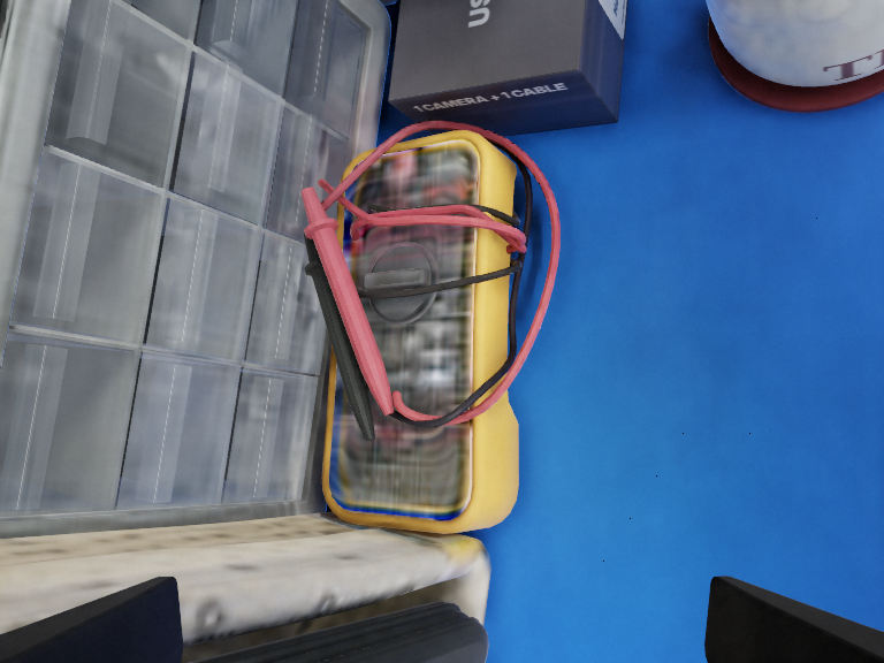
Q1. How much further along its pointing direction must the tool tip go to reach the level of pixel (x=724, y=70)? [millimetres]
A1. 209 mm forward.

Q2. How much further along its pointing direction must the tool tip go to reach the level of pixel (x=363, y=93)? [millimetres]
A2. 291 mm forward.

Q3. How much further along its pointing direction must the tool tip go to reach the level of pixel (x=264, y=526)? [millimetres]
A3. 165 mm forward.

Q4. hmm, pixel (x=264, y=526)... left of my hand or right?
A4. Confirmed: left.

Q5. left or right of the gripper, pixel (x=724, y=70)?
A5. Right, no doubt.

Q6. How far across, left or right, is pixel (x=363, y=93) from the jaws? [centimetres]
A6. Just about 4.1 cm to the left.

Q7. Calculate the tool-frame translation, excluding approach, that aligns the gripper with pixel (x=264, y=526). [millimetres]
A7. It's 73 mm to the left and 76 mm down in the gripper's frame.

